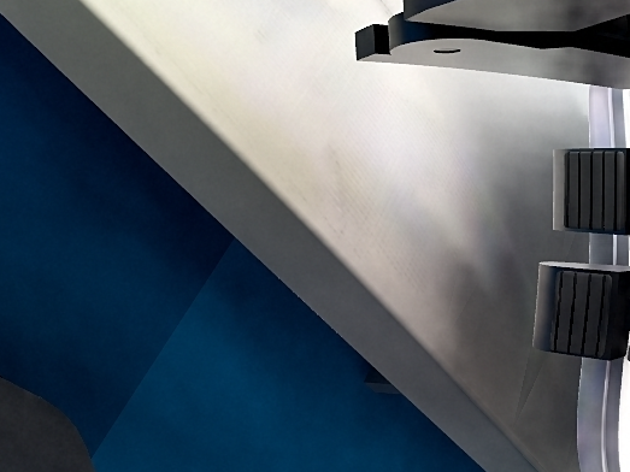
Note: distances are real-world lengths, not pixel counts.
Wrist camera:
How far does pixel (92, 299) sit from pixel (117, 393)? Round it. 15 cm
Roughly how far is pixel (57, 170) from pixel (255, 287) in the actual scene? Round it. 39 cm
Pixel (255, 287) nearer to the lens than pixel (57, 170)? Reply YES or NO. NO
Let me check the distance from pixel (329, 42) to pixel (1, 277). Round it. 72 cm
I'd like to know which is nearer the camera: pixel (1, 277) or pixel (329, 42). Pixel (329, 42)
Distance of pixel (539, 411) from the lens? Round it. 24 cm
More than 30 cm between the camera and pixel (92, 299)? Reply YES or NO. YES
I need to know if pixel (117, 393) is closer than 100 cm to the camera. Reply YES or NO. YES
